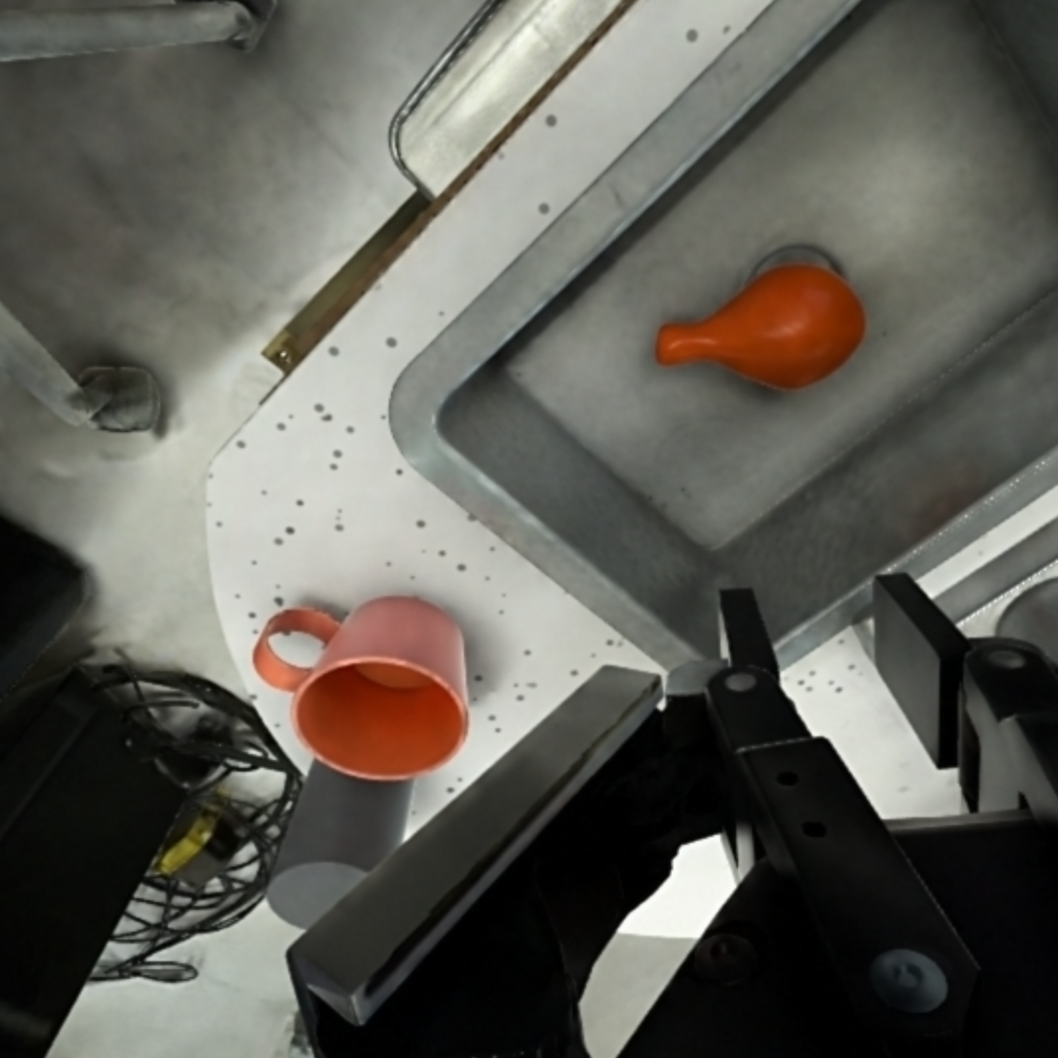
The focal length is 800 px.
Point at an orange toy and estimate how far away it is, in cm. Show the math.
Position in the image: (794, 346)
Endpoints: (738, 293), (789, 390)
Size in the image = √((789 - 738)² + (390 - 293)²) = 110 px
Physical size ≈ 4.2 cm
Depth = focal length · physical size / size in the image = 800 · 4.2 / 110 = 30.5 cm
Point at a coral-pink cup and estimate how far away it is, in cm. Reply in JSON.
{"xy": [374, 717], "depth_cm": 30.0}
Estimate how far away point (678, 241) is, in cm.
29.8
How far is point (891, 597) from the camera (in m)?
0.150
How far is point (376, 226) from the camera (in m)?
0.754
